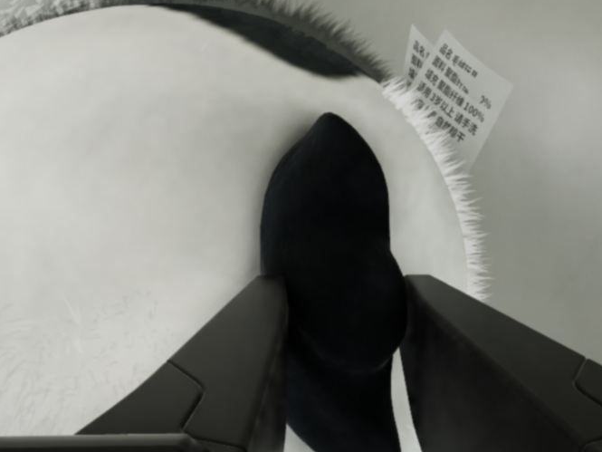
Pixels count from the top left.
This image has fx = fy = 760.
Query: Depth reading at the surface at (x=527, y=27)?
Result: It's 32.9 cm away.
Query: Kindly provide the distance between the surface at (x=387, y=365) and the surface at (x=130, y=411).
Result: About 5.1 cm, straight-line.
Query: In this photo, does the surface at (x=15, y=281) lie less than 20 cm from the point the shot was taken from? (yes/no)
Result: yes
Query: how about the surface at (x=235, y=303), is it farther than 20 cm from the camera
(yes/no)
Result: no
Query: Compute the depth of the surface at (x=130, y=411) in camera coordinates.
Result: I'd say 6.5 cm.
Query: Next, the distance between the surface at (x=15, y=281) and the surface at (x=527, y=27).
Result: Somewhere around 27.4 cm.
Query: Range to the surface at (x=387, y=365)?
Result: Maybe 10.8 cm.
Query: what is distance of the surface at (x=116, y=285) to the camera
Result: Somewhere near 11.4 cm.
